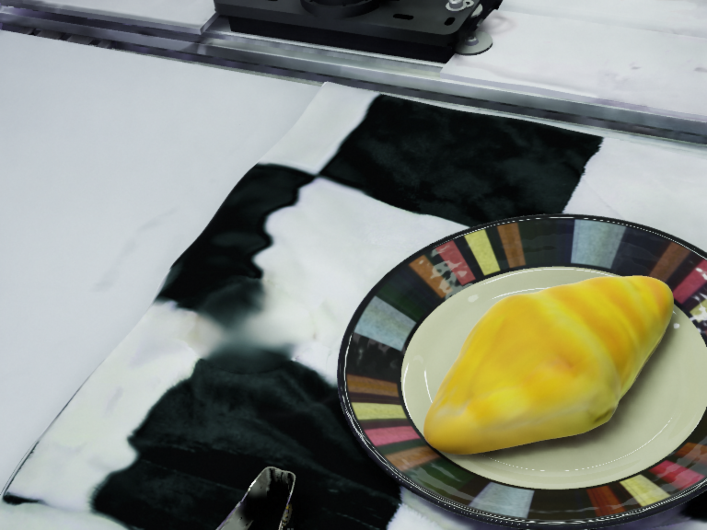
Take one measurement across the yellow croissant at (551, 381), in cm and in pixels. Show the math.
Actual size ≈ 7.5 cm
Edges: (532, 292), (563, 436)
Size in pixels = √((563 - 532)² + (436 - 292)²) = 147 px
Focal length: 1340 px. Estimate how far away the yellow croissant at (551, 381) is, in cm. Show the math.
Distance from the camera = focal length × actual size / size in pixels = 1340 × 7.5 / 147 = 68.4 cm
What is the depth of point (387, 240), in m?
0.799
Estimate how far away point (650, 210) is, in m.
0.793
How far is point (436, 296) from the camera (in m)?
0.749
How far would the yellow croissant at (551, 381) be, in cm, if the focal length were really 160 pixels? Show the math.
Distance from the camera = focal length × actual size / size in pixels = 160 × 7.5 / 147 = 8.2 cm
